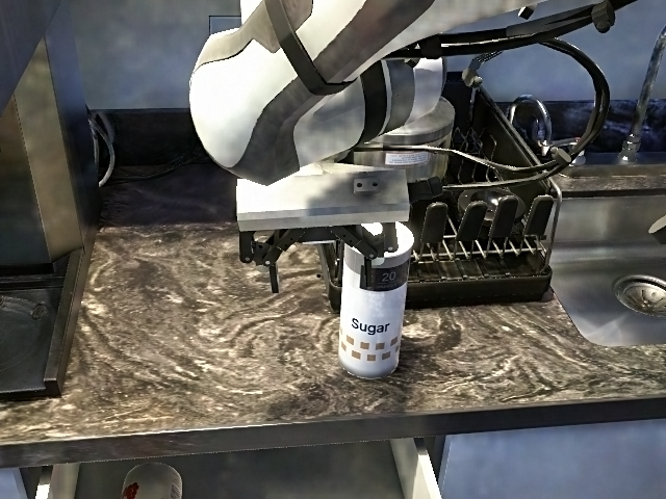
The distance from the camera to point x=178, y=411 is 86 cm.
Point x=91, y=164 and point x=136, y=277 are 19 cm apart.
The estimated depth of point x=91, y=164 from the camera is 112 cm.
